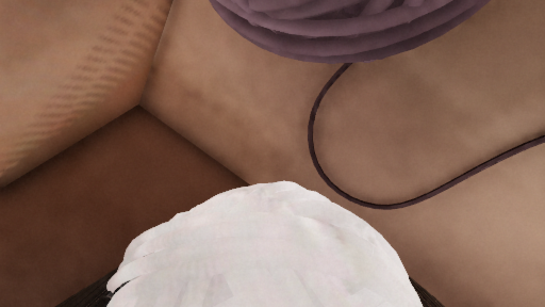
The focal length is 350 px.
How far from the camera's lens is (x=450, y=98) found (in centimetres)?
11.5

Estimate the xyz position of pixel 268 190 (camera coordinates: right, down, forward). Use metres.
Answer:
(-0.001, 0.008, 0.073)

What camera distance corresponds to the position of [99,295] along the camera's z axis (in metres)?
0.066

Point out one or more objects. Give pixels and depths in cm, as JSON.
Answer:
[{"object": "dark purple yarn strand", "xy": [361, 203], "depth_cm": 14.7}]

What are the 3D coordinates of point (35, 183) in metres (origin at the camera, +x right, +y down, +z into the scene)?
(-0.083, 0.011, 0.121)

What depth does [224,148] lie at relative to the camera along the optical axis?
16.3cm

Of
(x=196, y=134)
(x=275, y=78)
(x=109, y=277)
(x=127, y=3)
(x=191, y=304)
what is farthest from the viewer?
(x=196, y=134)

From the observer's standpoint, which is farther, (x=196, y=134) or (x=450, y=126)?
(x=196, y=134)

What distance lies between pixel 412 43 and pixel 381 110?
6.4 cm

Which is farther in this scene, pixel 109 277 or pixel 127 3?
pixel 127 3

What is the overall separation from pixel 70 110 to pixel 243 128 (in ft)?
0.216

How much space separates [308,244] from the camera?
58 mm

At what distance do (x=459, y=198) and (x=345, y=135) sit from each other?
0.162 feet

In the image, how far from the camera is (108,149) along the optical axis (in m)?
0.144

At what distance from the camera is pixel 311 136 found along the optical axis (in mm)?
139

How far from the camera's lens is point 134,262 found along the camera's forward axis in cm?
6.4

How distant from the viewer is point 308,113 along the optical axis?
13.7 cm
